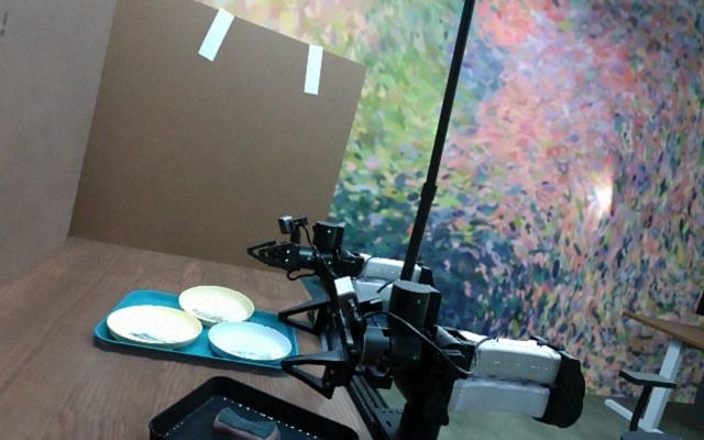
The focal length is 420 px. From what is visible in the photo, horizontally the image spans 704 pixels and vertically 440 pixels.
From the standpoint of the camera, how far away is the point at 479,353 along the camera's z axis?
2.103 feet

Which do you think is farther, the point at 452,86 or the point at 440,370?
the point at 452,86

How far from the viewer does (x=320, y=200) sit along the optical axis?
164.1cm

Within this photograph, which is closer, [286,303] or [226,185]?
[286,303]

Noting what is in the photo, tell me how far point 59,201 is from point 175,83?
0.52m

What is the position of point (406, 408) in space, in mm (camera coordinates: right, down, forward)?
(86, 299, 663)

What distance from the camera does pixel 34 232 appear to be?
1055 millimetres

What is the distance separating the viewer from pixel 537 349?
0.70m

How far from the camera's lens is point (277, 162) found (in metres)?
1.56

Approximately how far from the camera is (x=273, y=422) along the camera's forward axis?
0.67 meters

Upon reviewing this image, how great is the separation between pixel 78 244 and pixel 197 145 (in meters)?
0.49

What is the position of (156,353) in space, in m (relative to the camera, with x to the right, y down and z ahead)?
(-0.379, 0.259, 0.811)

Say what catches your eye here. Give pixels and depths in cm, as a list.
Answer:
- sponge (228, 427): 62.5 cm
- white plate (261, 338): 99.7 cm
- pale yellow plate (179, 329): 92.6 cm

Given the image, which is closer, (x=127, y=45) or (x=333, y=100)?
(x=127, y=45)

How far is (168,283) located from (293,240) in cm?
43.0

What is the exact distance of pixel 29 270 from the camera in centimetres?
104.4

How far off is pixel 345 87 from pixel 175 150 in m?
0.66

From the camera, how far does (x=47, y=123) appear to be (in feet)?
3.21
